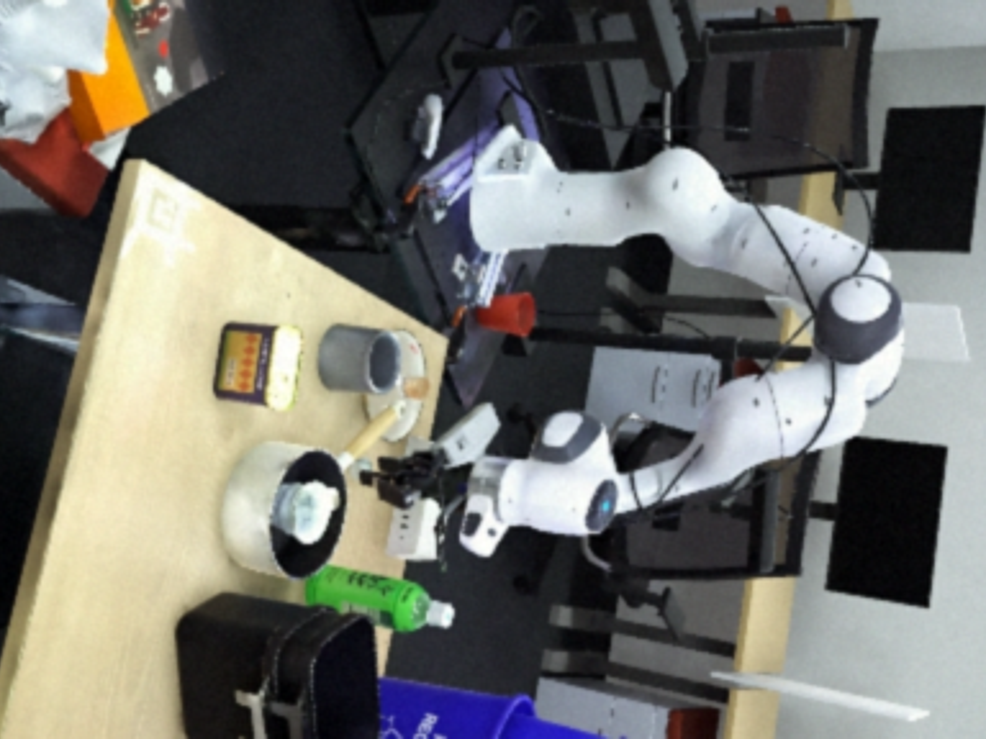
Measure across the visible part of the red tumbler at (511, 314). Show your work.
Real size ≈ 10.3 cm
Opposite edges: (477, 314), (533, 314)
Size in pixels = 533 - 477 = 56 px
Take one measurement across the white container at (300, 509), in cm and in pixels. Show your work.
Real size ≈ 7.1 cm
Opposite edges: (287, 533), (316, 482)
Size in pixels = √((316 - 287)² + (533 - 482)²) = 59 px
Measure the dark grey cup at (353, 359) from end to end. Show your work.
Real size ≈ 11.6 cm
Opposite edges: (318, 356), (400, 363)
Size in pixels = √((400 - 318)² + (363 - 356)²) = 82 px
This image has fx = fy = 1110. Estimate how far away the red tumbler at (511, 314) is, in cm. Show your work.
Distance from the camera = focal length × real size / size in pixels = 1110 × 10.3 / 56 = 204.2 cm
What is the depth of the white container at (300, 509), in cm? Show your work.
Distance from the camera = focal length × real size / size in pixels = 1110 × 7.1 / 59 = 133.6 cm
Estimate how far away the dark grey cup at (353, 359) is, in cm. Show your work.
Distance from the camera = focal length × real size / size in pixels = 1110 × 11.6 / 82 = 157.0 cm
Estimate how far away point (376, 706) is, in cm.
128.5
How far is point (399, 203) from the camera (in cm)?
168.4
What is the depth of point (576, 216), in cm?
168.6
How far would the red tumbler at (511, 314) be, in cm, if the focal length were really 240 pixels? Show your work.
Distance from the camera = focal length × real size / size in pixels = 240 × 10.3 / 56 = 44.1 cm
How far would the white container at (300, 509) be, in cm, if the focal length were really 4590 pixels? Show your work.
Distance from the camera = focal length × real size / size in pixels = 4590 × 7.1 / 59 = 552.4 cm
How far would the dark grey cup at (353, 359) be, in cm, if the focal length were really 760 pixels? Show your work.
Distance from the camera = focal length × real size / size in pixels = 760 × 11.6 / 82 = 107.5 cm
